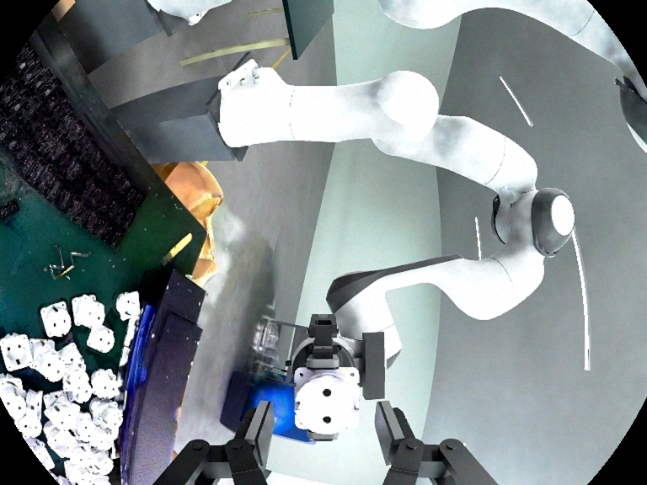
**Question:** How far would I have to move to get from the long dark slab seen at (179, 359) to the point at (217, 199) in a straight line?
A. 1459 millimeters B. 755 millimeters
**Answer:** B.

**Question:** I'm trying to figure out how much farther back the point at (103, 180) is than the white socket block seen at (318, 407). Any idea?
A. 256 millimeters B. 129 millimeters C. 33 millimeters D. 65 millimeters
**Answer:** B.

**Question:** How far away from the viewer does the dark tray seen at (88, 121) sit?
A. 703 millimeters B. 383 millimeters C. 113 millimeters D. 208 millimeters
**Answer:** D.

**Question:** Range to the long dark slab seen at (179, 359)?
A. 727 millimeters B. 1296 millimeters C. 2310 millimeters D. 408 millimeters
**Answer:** D.

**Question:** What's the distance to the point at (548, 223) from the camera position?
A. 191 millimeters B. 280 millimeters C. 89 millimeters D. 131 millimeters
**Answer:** B.

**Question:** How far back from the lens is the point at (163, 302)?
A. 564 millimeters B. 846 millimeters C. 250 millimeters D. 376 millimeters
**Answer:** D.

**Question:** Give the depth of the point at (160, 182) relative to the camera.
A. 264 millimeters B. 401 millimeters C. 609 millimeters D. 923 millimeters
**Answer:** B.

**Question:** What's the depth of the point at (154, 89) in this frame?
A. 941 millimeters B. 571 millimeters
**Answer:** A.

